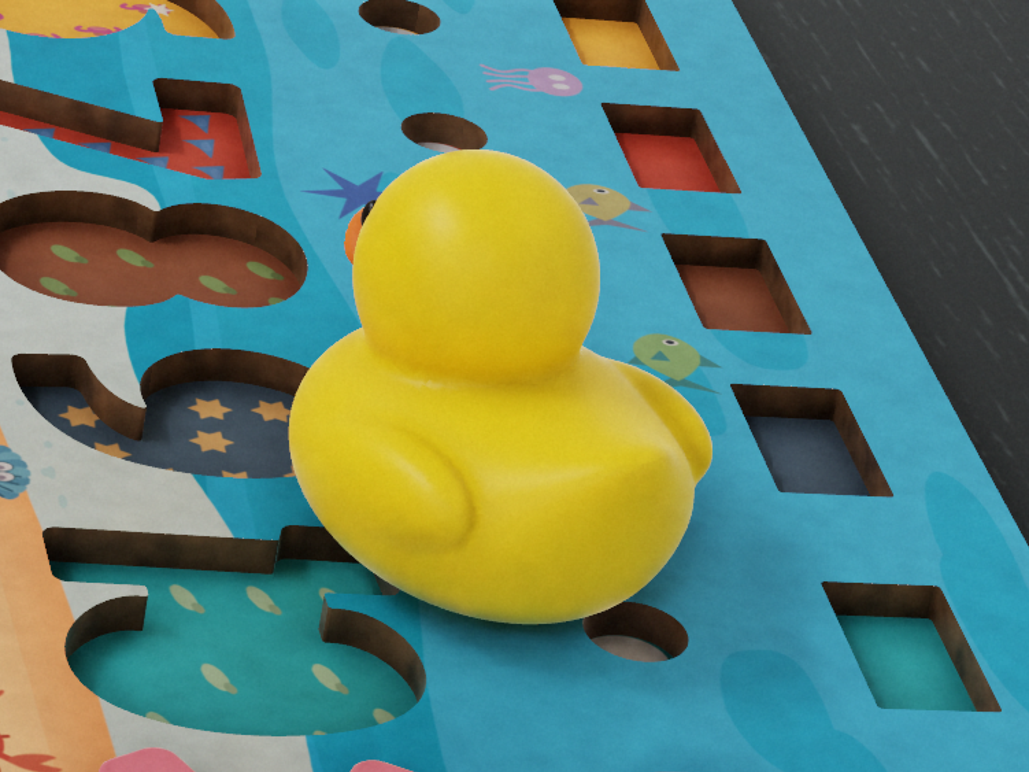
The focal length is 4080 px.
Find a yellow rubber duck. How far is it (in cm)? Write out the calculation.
Pixel: (458, 261)
Edges: (360, 210), (593, 614)
Apparent span = √((593 − 360)² + (614 − 210)²) = 466 px
Real span ≈ 5.1 cm
Distance = focal length × real span / apparent span = 4080 × 5.1 / 466 = 44.7 cm
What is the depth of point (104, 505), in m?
0.452
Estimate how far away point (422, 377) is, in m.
0.439
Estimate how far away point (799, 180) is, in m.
0.551
